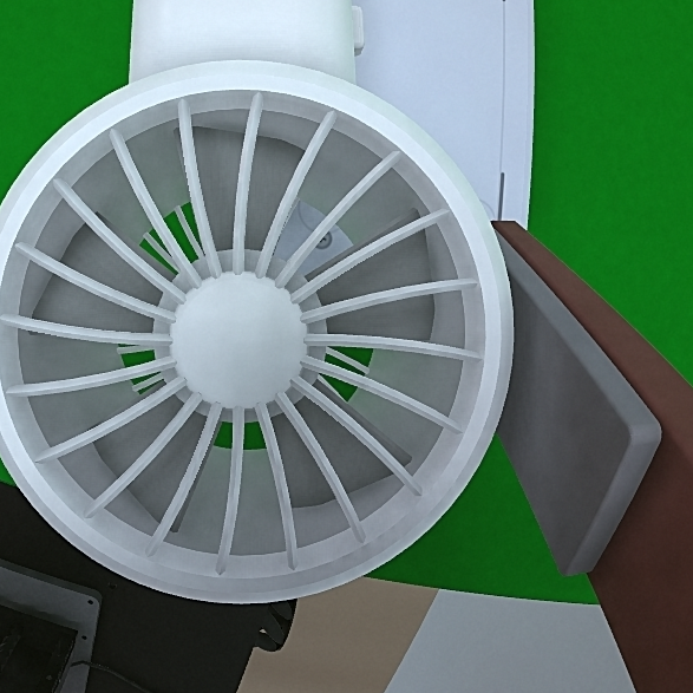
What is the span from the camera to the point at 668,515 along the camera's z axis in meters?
0.04

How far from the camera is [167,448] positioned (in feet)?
0.22

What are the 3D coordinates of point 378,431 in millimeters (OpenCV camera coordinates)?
(4, 9, 65)

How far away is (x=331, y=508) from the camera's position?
0.07 metres

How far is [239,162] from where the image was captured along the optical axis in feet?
0.21

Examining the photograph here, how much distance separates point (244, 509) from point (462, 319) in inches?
1.45

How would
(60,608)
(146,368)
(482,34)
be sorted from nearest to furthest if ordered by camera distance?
(146,368) → (482,34) → (60,608)

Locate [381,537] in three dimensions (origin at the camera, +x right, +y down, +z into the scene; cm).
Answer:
(0.4, 1.9, 5.8)

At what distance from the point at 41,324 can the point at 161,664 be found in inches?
29.49

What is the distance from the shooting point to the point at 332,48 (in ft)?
0.22

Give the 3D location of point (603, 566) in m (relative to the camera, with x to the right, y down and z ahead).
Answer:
(0.024, 0.020, 0.049)

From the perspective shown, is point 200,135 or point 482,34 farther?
point 482,34

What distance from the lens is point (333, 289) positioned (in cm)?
6.6

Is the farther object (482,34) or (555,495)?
(482,34)

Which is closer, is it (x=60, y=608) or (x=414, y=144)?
(x=414, y=144)

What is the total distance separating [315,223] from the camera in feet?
0.44

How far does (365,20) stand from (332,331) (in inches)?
3.60

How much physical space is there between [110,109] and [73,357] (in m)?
0.04

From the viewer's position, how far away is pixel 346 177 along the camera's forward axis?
0.07 meters

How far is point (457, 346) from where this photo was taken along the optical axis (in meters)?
0.07

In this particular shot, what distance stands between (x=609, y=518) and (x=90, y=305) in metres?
0.06

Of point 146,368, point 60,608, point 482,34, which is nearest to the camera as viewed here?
point 146,368
